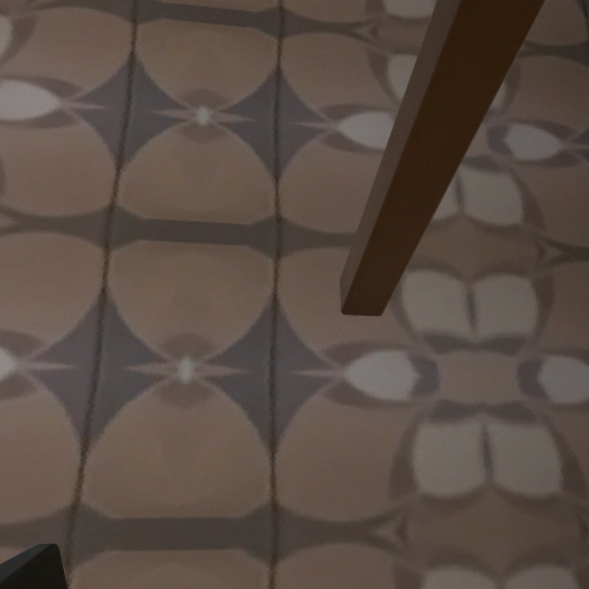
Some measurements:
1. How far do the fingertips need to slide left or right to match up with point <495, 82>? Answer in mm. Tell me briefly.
Roughly 87 mm right for point <495, 82>.
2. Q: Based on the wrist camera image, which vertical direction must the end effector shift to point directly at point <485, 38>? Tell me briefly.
It's up.
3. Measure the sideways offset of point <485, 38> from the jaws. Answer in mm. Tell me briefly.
For point <485, 38>: 74 mm right.
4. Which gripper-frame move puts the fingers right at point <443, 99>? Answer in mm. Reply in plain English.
53 mm right, 25 mm up and 434 mm forward in the gripper frame.
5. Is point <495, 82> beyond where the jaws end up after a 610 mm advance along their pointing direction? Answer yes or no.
No.
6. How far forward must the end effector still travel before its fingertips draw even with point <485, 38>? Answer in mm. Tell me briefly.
That'd be 395 mm.
